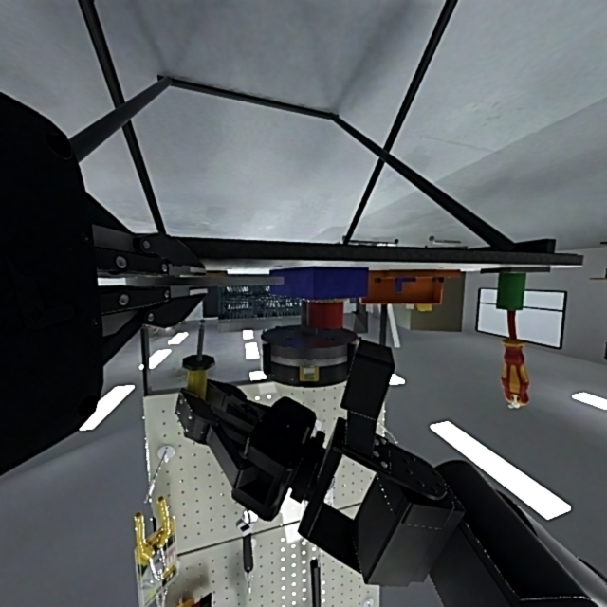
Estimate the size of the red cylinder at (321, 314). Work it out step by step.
Real span ≈ 5.0 cm
Opposite edges: (307, 314), (344, 315)
Span in pixels = sqrt((344 - 307)^2 + (315 - 314)^2) = 37 px
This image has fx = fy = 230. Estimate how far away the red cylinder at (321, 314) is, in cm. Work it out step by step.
Depth = focal length * real span / span in pixels = 230 * 5.0 / 37 = 31.1 cm
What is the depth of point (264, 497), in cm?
18.3
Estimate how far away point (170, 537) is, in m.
0.464
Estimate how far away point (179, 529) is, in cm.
52.9
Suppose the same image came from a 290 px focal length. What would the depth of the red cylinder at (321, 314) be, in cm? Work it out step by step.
Depth = focal length * real span / span in pixels = 290 * 5.0 / 37 = 39.2 cm
